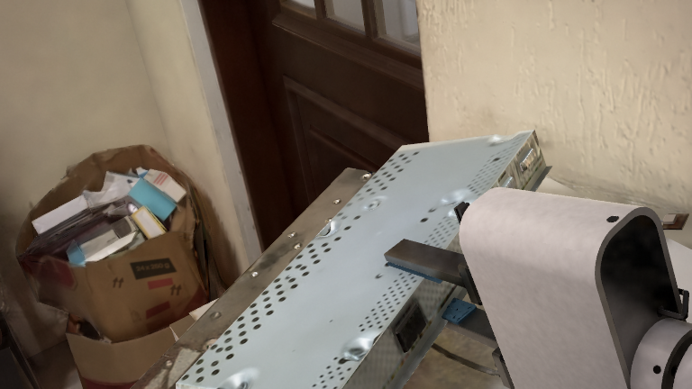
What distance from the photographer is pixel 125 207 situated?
6.397 ft

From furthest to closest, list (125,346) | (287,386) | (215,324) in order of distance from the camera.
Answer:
(125,346) → (215,324) → (287,386)

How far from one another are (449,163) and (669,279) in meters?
0.27

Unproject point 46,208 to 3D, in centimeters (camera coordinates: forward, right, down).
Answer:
(194.1, -77.6, 3.6)

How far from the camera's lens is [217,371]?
1.524 ft

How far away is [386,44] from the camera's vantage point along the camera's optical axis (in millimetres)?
1261

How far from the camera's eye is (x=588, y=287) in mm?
319

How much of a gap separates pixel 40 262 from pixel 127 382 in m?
0.38

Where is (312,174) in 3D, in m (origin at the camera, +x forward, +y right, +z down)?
(1.774, -0.080, -0.048)

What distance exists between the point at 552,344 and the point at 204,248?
1.89m

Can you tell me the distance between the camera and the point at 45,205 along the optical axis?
1.94 meters

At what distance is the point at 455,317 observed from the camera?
47.0 centimetres

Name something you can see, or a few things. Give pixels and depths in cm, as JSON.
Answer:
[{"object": "small brown component", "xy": [677, 224], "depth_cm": 61.2}]

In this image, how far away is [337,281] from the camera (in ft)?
1.66

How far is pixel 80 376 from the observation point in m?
1.97

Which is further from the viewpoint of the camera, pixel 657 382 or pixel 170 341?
pixel 170 341

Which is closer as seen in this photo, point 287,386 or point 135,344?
point 287,386

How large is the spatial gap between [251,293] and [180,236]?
1.23m
